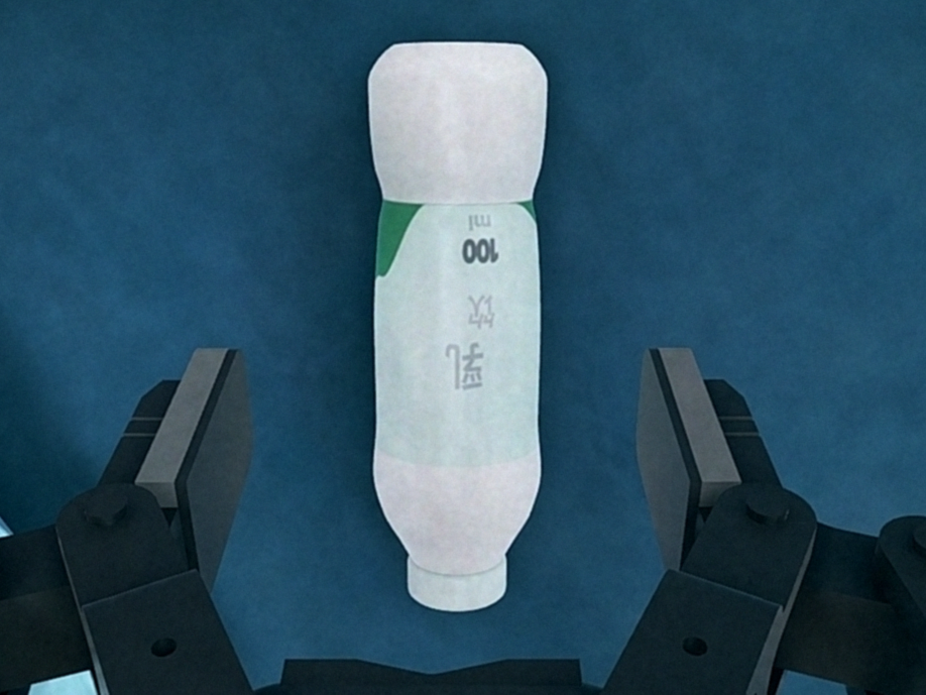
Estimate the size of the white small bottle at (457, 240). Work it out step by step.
True size ~ 10.9 cm
Endpoints: (457, 42), (457, 574)
Size in pixels = 574 - 42 = 532 px
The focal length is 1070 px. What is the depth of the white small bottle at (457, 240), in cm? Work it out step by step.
Depth = focal length * true size / size in pixels = 1070 * 10.9 / 532 = 21.9 cm
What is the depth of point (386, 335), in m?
0.220
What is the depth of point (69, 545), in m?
0.126
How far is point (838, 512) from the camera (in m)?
0.259
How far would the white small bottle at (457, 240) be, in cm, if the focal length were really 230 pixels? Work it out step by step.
Depth = focal length * true size / size in pixels = 230 * 10.9 / 532 = 4.7 cm
